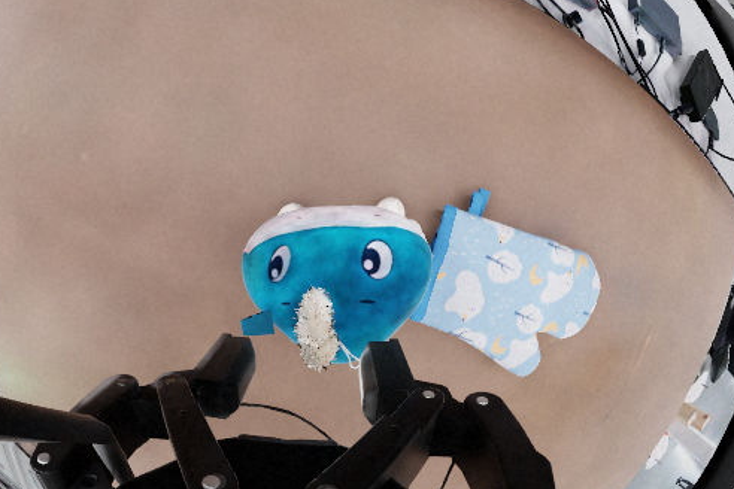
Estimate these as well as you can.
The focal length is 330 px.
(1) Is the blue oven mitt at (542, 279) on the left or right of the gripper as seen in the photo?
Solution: right
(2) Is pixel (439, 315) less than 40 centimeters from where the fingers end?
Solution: yes
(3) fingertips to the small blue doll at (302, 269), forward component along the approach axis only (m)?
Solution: 0.032 meters
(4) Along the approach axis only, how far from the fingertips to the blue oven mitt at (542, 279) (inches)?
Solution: 6.8 inches
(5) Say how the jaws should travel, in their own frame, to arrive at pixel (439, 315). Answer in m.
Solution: 0.126 meters right; 0.042 meters down; 0.167 meters forward
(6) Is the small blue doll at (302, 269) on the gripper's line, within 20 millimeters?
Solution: no
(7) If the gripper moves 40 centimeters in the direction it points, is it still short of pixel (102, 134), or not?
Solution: no
